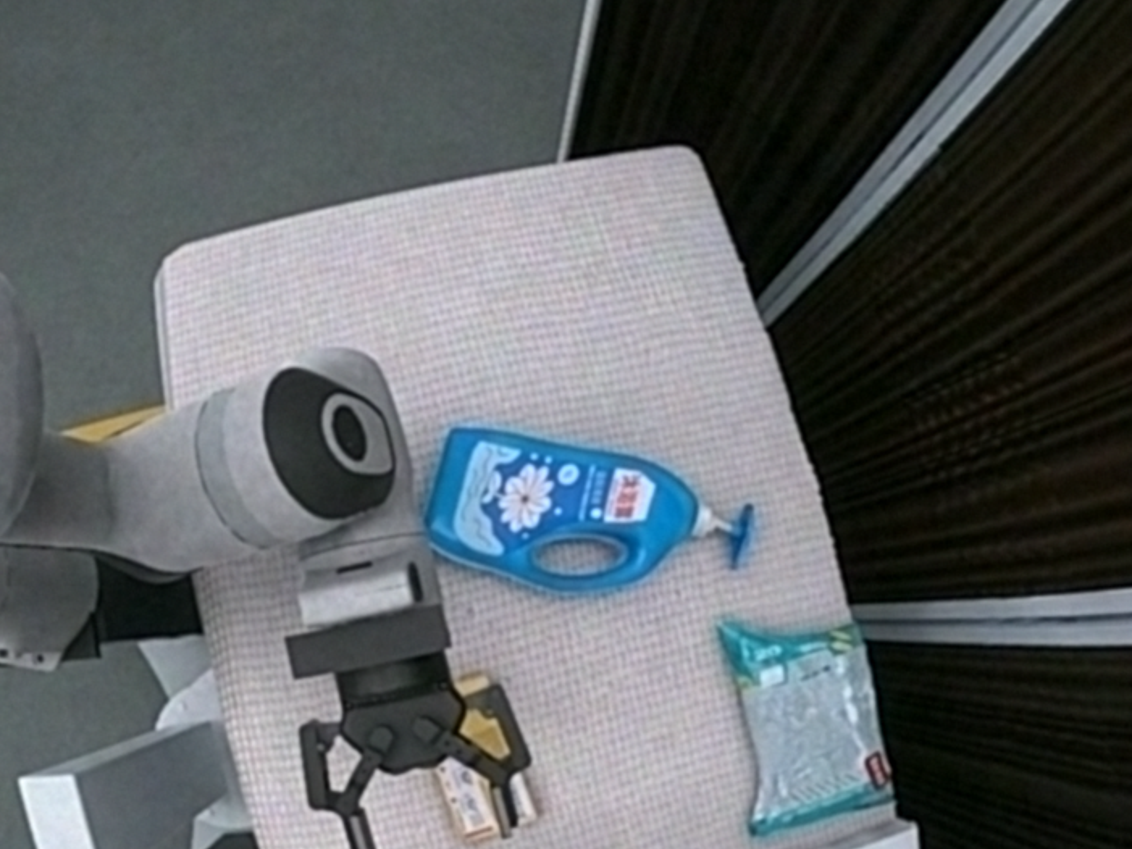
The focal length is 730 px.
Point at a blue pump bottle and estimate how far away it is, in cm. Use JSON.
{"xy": [532, 486], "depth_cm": 63.9}
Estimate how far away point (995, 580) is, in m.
0.680
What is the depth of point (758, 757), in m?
0.632
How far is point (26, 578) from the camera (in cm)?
54.6
